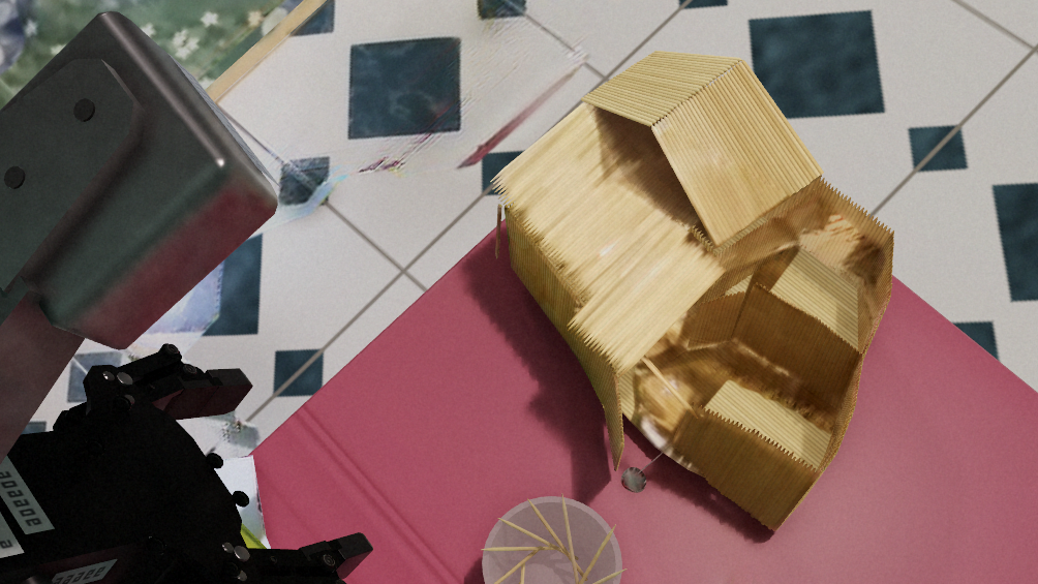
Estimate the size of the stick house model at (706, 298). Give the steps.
Actual size ≈ 21.9 cm
Edges: (555, 126), (838, 449)
Size in the image = sqrt((838 - 555)^2 + (449 - 126)^2) = 429 px
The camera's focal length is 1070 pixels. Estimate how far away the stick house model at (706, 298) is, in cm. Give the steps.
Depth = focal length * actual size / size in the image = 1070 * 21.9 / 429 = 54.6 cm
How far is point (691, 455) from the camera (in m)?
0.548
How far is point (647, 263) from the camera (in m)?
0.515
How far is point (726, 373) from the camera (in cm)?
56.5
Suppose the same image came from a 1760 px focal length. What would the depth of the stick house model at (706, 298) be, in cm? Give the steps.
Depth = focal length * actual size / size in the image = 1760 * 21.9 / 429 = 89.8 cm
